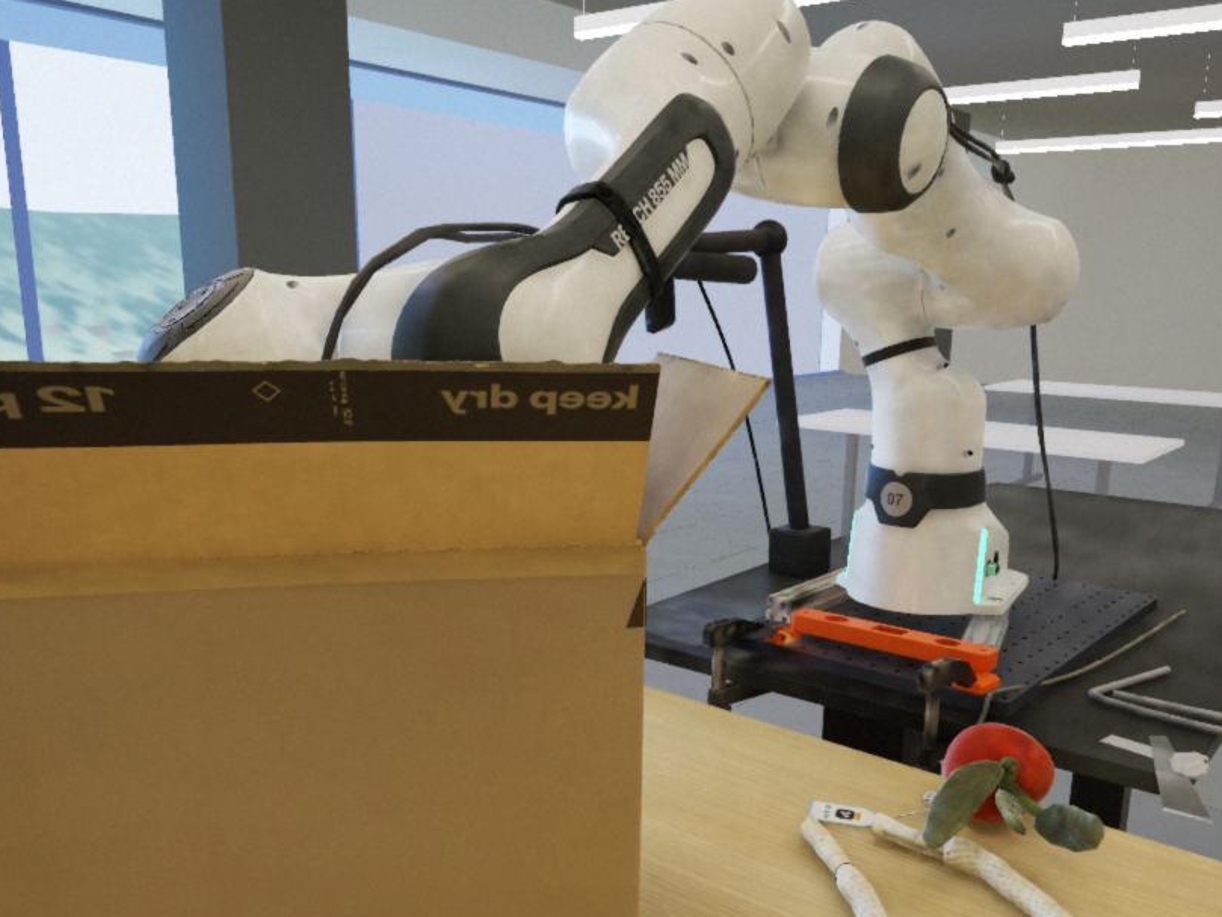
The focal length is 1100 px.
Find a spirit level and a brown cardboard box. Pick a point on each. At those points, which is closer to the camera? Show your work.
Spirit level: pixel (833, 626), depth ≈ 107.0 cm
Brown cardboard box: pixel (311, 688), depth ≈ 50.3 cm
Compare the depths: 50.3 < 107.0
Closer: brown cardboard box
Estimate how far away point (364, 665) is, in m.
0.506
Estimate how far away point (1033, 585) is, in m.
1.324
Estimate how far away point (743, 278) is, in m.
1.317
